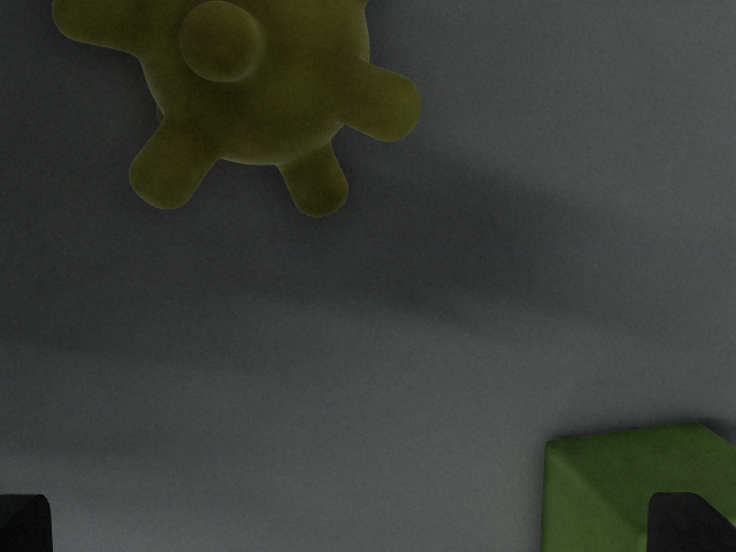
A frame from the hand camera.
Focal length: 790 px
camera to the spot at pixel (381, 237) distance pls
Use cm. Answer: I'd say 21.6 cm.
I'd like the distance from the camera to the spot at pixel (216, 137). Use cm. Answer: I'd estimate 15.5 cm.
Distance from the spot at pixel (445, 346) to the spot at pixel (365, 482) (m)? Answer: It comes to 0.047 m.
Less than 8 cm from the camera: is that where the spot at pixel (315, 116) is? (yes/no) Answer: No.
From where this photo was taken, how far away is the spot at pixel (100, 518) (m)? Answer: Roughly 0.217 m.
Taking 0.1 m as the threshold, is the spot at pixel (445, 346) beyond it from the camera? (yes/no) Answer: Yes.
